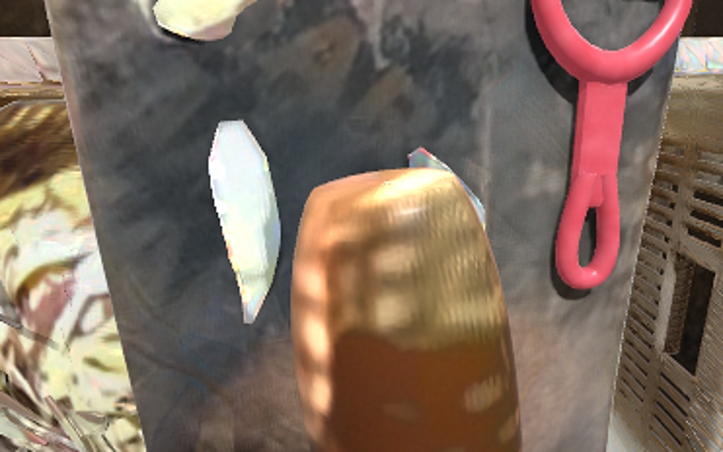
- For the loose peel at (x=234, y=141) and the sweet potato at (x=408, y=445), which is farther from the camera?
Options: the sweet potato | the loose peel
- the loose peel
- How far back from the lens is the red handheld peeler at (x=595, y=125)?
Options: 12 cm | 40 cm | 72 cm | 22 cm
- 12 cm
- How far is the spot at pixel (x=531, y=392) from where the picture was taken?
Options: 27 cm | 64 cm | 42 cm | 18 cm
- 18 cm
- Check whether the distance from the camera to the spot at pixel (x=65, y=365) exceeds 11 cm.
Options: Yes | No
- Yes
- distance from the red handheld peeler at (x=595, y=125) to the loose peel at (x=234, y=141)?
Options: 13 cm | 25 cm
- 13 cm
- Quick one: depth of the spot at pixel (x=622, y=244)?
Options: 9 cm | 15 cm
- 15 cm
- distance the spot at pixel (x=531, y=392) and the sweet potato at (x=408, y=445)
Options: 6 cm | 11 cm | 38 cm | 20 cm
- 11 cm
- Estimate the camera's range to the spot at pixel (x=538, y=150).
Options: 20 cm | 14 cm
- 14 cm
